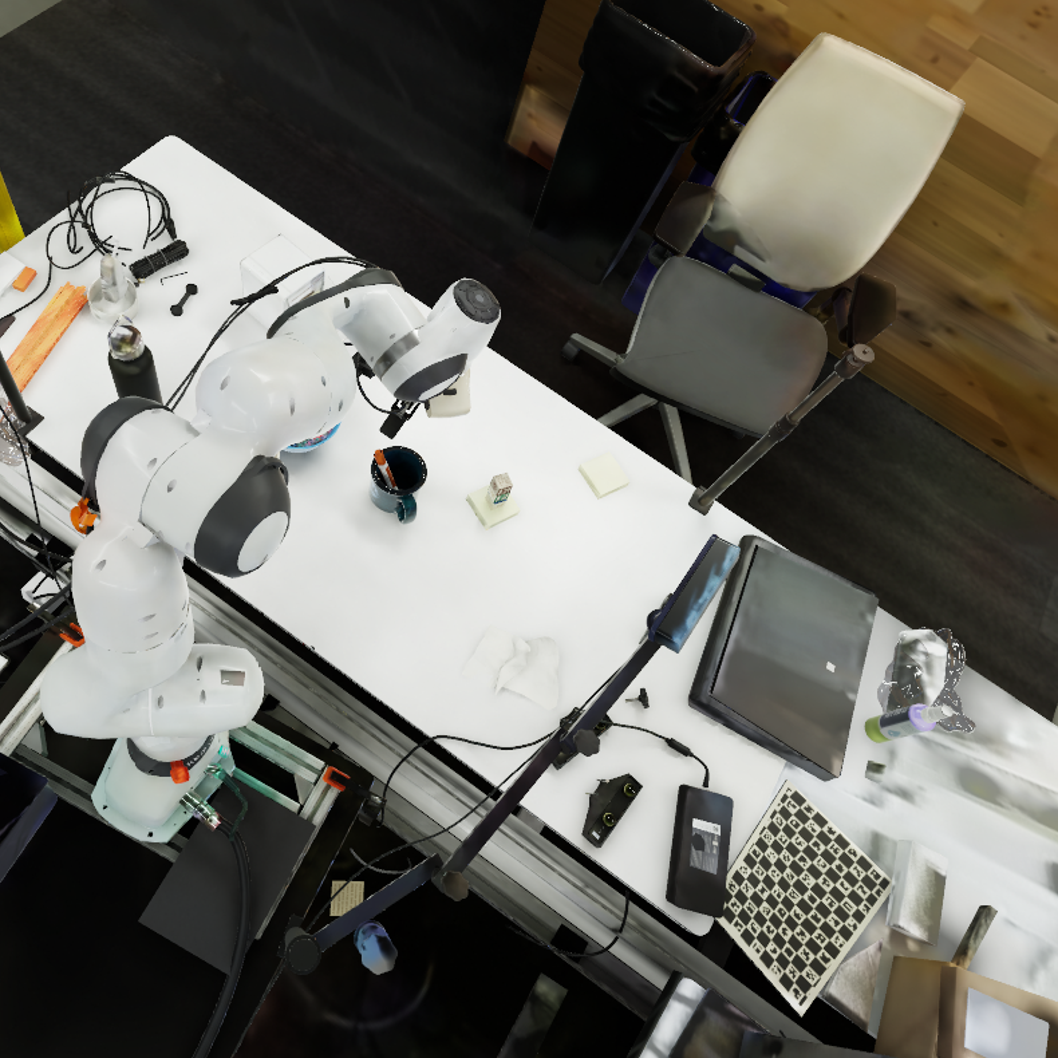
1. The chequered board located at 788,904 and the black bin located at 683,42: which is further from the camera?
the black bin
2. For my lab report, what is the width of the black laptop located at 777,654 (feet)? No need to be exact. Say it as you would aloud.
one foot
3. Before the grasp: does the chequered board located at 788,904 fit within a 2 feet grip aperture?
yep
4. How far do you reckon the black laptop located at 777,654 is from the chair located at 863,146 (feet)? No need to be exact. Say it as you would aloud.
four feet
